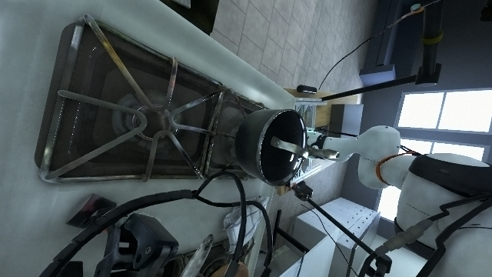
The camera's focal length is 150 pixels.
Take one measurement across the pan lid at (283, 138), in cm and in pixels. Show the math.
Actual span ≈ 16.7 cm
Edges: (283, 109), (283, 185)
Apparent span = 185 − 109 = 76 px
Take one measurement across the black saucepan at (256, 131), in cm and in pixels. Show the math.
Actual span ≈ 14.0 cm
Edges: (247, 173), (262, 109)
Apparent span = √((262 − 247)² + (173 − 109)²) = 66 px
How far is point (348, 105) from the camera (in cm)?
110.0
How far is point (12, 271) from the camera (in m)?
0.18
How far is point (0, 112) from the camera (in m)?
0.16
